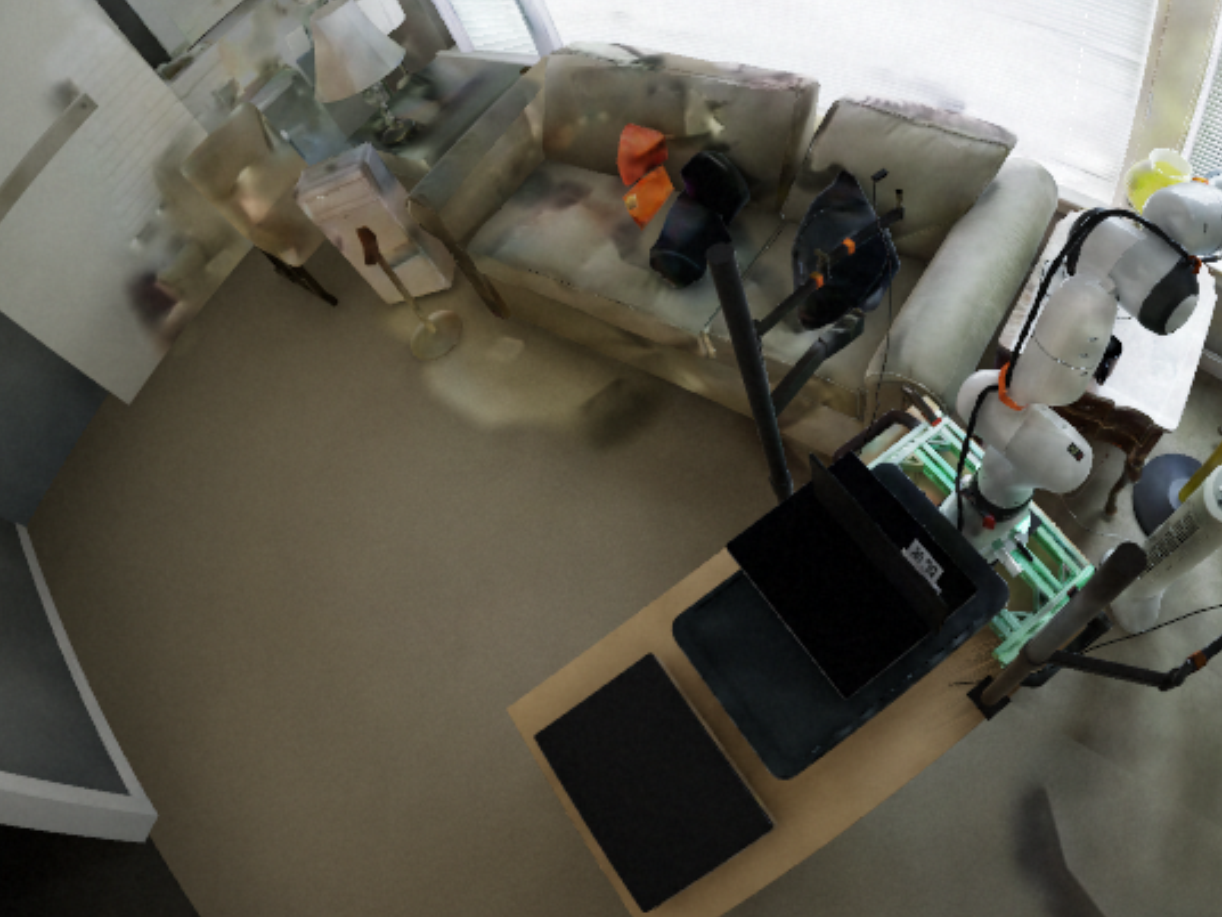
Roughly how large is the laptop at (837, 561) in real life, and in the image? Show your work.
Real size ≈ 34.6 cm
Endpoints: (784, 501), (914, 646)
Apparent size = √((914 − 784)² + (646 − 501)²) = 195 px
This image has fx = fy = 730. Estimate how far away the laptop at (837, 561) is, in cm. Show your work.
Distance = focal length × real size / apparent size = 730 × 34.6 / 195 = 129.5 cm
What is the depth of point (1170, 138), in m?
1.537
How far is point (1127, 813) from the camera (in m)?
1.722
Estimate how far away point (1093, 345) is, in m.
0.879
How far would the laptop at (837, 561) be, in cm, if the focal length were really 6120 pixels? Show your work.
Distance = focal length × real size / apparent size = 6120 × 34.6 / 195 = 1085.9 cm
